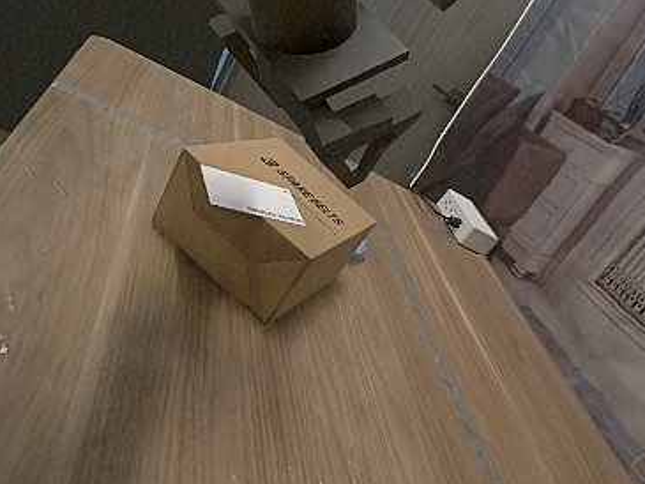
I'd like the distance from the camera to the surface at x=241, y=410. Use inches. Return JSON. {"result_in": 14.0}
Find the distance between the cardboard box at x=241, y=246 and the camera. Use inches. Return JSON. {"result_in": 16.7}
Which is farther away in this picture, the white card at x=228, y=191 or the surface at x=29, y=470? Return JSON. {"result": "white card at x=228, y=191"}
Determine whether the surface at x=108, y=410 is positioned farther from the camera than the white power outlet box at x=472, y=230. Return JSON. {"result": false}
